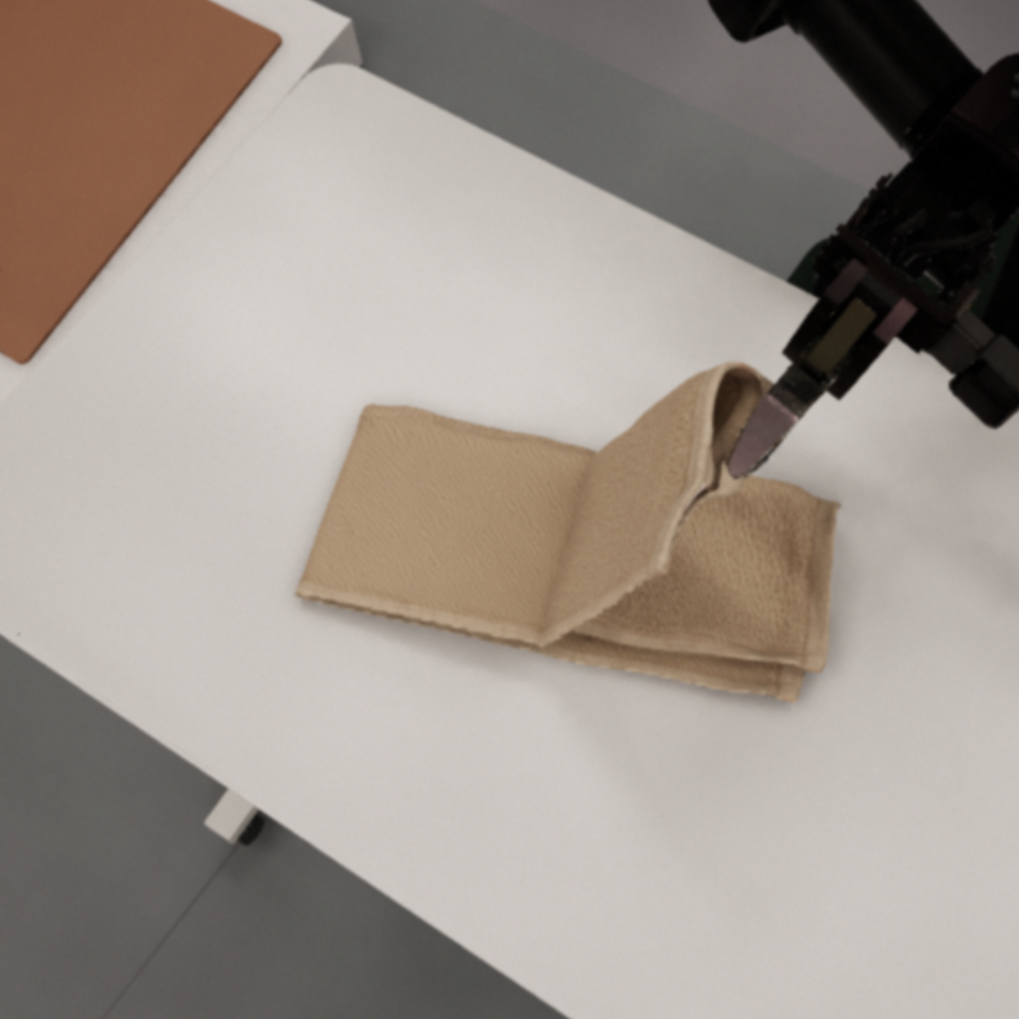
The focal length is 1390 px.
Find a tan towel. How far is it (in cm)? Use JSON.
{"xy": [587, 560], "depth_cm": 98.0}
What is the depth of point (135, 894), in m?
1.79
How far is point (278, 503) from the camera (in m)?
1.10
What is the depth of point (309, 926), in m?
1.77
